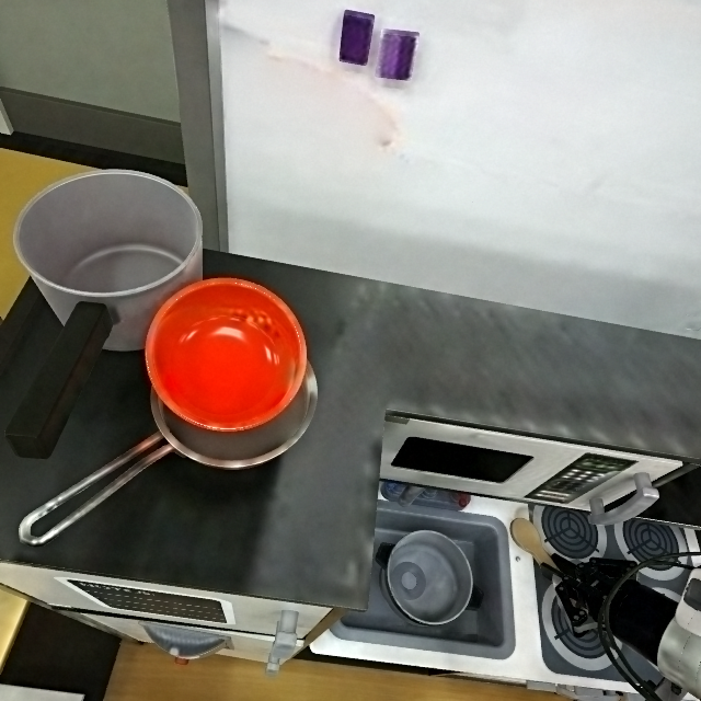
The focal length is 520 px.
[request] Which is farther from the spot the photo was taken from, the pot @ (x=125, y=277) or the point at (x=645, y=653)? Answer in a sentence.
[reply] I think the point at (x=645, y=653).
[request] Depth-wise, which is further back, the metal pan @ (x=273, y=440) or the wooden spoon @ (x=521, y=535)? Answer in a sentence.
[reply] The wooden spoon lies farther out.
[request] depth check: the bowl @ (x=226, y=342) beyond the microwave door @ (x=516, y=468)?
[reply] No
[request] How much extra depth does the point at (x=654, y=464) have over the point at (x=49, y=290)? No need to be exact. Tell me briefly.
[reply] Something like 0.11 m.
